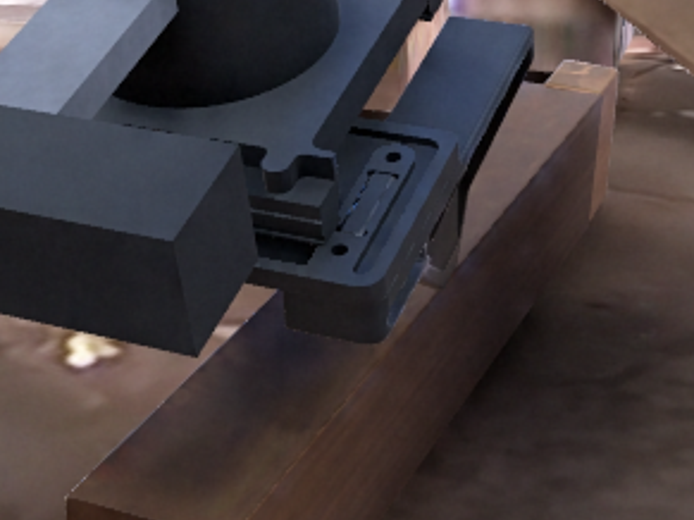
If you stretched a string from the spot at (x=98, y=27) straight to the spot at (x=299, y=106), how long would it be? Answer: 1.9 in
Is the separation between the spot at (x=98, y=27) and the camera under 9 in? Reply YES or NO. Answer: NO
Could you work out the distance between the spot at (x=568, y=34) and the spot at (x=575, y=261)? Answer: 5.5 in
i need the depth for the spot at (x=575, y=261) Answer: 23.8 in
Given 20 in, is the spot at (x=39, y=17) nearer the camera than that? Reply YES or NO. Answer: YES
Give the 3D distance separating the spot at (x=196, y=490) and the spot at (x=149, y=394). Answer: 6.0 in
